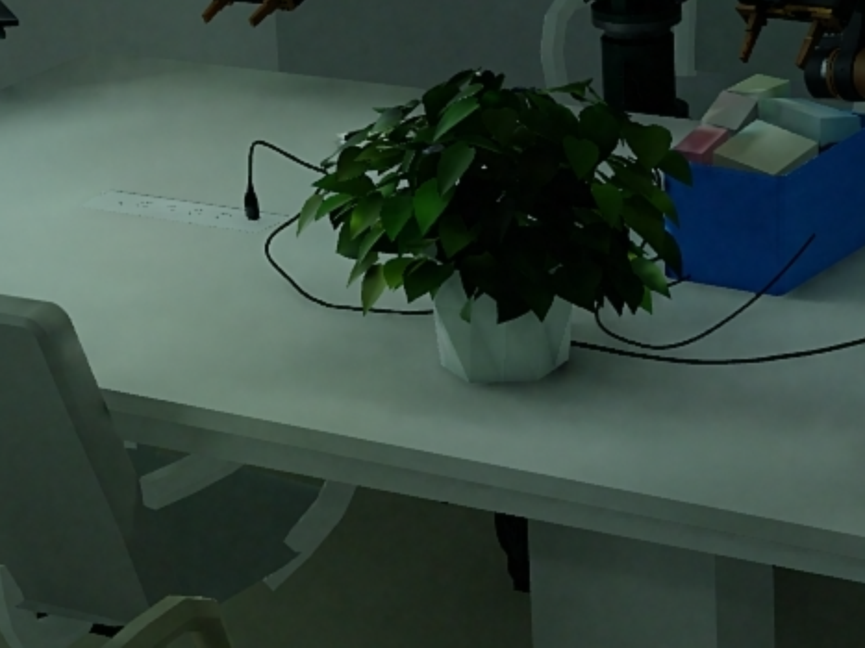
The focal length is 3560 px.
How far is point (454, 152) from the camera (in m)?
3.758
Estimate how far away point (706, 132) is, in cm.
412.7
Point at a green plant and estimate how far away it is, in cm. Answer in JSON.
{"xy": [519, 328], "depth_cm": 383.4}
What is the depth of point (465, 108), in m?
3.780
